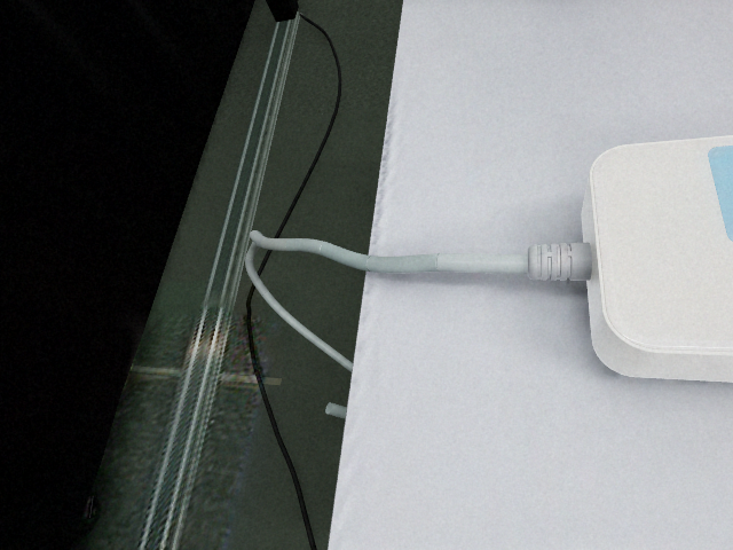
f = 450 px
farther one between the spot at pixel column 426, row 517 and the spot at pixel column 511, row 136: The spot at pixel column 511, row 136
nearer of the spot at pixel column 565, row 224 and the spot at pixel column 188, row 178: The spot at pixel column 565, row 224
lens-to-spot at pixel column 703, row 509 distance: 5.2 inches
